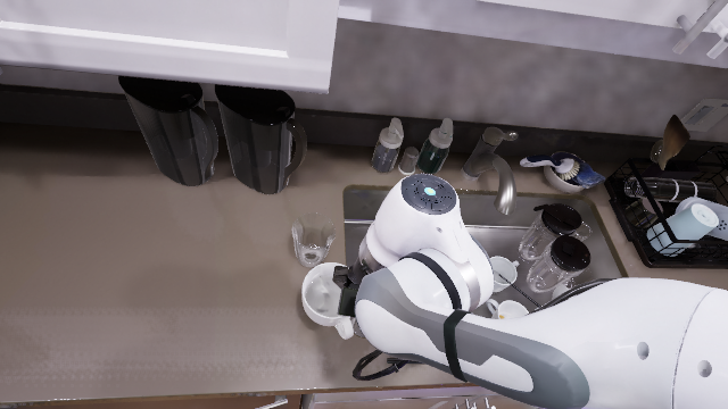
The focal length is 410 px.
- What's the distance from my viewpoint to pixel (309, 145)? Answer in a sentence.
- In this image, the depth of pixel (309, 145) is roughly 1098 millimeters.
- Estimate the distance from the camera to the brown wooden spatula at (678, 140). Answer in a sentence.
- The distance between the lens and the brown wooden spatula at (678, 140) is 972 millimeters.
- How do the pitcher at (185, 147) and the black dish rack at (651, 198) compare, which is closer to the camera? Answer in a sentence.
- Between the pitcher at (185, 147) and the black dish rack at (651, 198), the one more in the foreground is the pitcher.
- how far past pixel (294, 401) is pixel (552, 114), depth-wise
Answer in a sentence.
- The depth of pixel (552, 114) exceeds that of pixel (294, 401) by 164 millimeters.
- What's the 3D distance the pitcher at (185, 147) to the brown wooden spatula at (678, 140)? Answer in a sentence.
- As the crow flies, the pitcher at (185, 147) to the brown wooden spatula at (678, 140) is 1132 millimeters.
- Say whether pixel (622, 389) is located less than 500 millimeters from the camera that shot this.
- yes
